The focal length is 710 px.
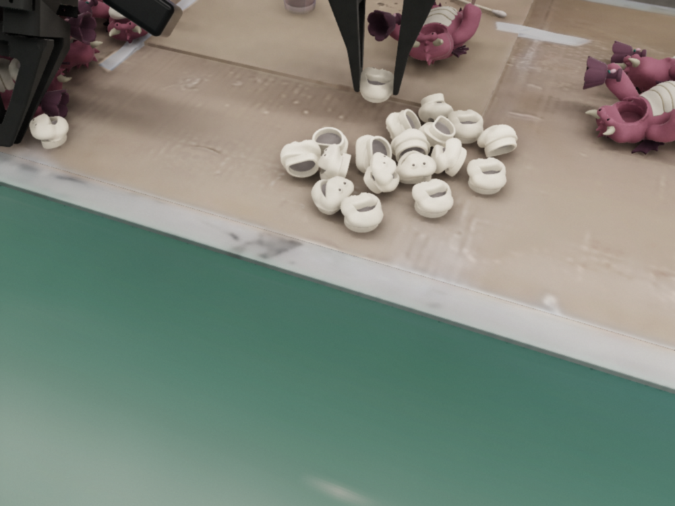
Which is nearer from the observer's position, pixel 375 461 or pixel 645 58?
pixel 375 461

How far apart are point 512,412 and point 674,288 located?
13.0 centimetres

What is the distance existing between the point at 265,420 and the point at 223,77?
0.31 m

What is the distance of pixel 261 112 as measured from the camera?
51.7cm

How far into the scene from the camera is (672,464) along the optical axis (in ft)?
1.06

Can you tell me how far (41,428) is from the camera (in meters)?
0.33

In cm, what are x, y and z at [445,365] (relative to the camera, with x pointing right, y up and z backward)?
(5.5, -5.7, -36.1)

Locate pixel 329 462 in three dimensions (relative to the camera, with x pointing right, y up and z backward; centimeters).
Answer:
(-0.4, -9.6, -32.2)

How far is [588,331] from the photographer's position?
0.37 m

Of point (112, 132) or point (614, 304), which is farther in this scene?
point (112, 132)

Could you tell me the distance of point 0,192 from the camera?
1.495 ft

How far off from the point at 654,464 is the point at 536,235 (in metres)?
0.15

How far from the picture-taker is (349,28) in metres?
0.46

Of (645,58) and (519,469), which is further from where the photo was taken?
(645,58)

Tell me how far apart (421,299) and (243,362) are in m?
0.10

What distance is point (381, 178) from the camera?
43.4 cm

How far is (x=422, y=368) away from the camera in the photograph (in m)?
0.36
